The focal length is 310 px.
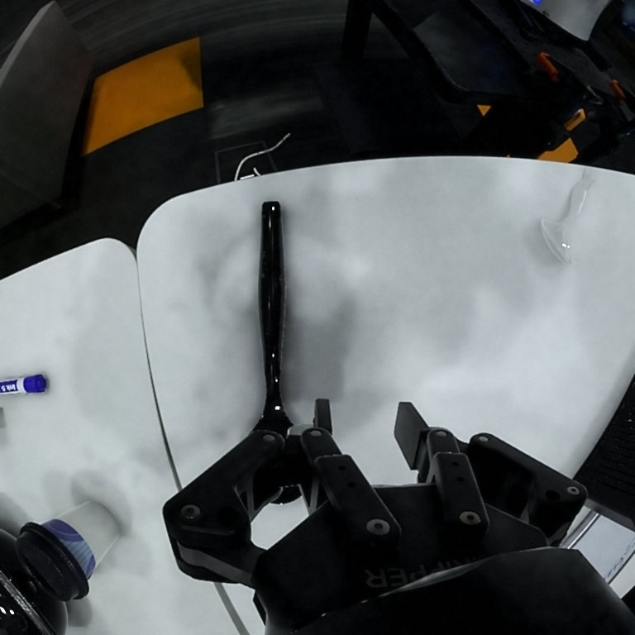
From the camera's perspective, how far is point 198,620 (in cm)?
21.8

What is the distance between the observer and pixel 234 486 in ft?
0.262

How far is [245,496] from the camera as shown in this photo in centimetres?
8.9

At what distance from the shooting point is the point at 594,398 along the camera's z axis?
0.258m

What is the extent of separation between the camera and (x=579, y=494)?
66mm

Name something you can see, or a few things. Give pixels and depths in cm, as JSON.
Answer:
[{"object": "black spoon", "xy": [272, 306], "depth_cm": 23.5}, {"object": "clear spoon", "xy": [580, 193], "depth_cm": 26.9}]

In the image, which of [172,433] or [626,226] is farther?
[626,226]

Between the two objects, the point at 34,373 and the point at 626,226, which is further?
the point at 626,226

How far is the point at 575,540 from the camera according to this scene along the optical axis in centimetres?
22.9

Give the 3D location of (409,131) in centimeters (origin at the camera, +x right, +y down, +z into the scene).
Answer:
(32.0, -64.5, 91.3)

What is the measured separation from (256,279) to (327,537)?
21.2 centimetres

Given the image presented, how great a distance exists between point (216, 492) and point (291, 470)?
40 mm

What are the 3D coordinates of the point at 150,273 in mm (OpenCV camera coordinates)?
(-149, -39, 248)

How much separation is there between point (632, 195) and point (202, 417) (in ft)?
2.212

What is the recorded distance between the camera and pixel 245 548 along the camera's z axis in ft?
0.213

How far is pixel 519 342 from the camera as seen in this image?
0.845 feet

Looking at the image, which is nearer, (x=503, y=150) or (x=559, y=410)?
(x=559, y=410)

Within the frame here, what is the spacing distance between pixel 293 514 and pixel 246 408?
0.108 metres
